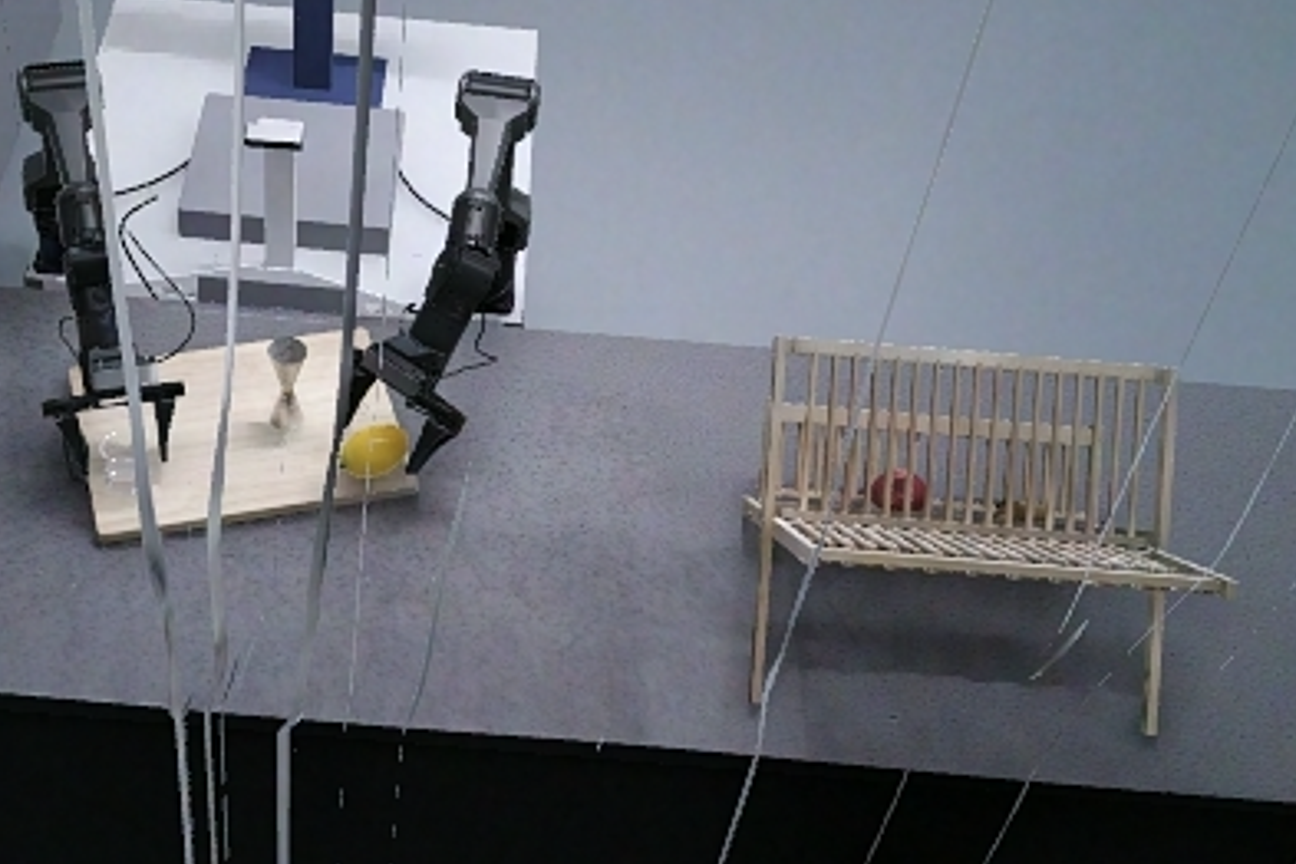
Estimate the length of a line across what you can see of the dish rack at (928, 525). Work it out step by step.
Real size ≈ 45.5 cm
Edges: (749, 518), (1166, 550)
Size in pixels = √((1166 - 749)² + (550 - 518)²) = 418 px
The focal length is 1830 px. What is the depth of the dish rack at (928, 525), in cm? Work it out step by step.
Distance from the camera = focal length × real size / size in pixels = 1830 × 45.5 / 418 = 199.2 cm
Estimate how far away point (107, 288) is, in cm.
206.6
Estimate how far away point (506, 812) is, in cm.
207.1
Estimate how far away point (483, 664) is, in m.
2.001
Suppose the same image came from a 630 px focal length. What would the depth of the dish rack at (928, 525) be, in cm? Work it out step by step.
Distance from the camera = focal length × real size / size in pixels = 630 × 45.5 / 418 = 68.6 cm
